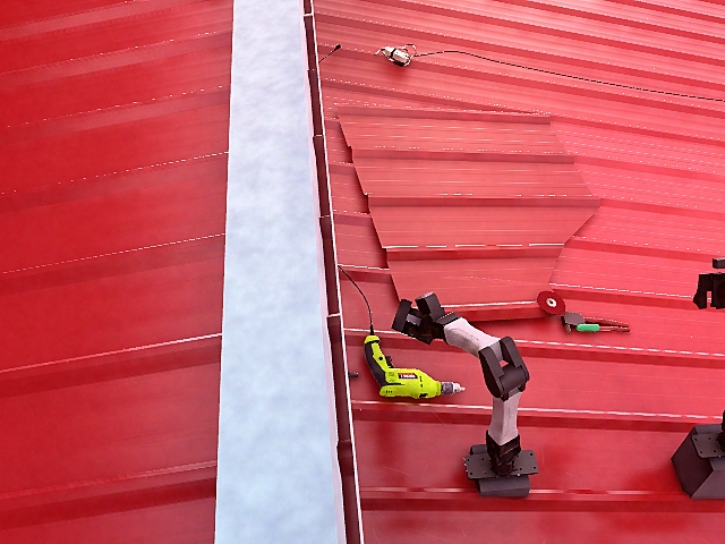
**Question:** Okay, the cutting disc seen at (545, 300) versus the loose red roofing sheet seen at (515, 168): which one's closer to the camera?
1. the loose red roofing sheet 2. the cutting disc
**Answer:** 2.

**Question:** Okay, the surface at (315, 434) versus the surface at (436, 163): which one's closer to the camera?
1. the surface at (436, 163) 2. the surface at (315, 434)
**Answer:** 2.

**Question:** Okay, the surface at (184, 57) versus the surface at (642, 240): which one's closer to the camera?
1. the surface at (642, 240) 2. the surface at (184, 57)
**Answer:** 2.

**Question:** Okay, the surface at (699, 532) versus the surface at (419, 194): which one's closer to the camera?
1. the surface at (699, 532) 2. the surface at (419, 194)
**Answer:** 1.

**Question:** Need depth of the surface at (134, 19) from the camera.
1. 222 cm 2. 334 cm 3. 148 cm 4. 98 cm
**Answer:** 1.

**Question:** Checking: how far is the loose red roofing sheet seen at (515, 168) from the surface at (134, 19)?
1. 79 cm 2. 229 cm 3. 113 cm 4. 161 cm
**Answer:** 4.

